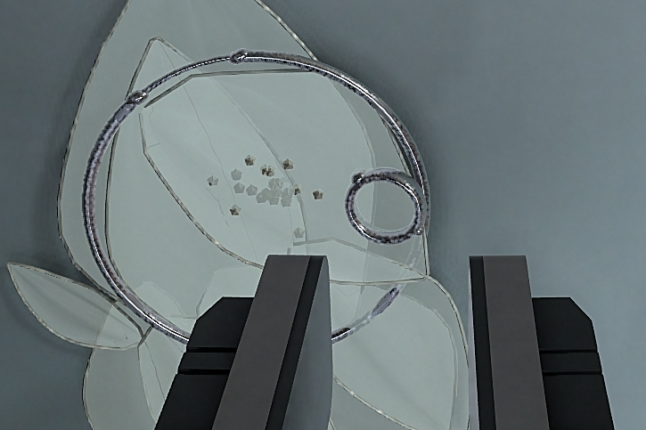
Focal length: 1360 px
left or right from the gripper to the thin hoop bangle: left
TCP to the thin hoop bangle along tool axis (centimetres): 4.3
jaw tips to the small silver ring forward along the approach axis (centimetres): 4.3
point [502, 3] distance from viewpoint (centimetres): 19.6
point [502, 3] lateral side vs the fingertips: right
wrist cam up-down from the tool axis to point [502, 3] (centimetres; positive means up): 2.6
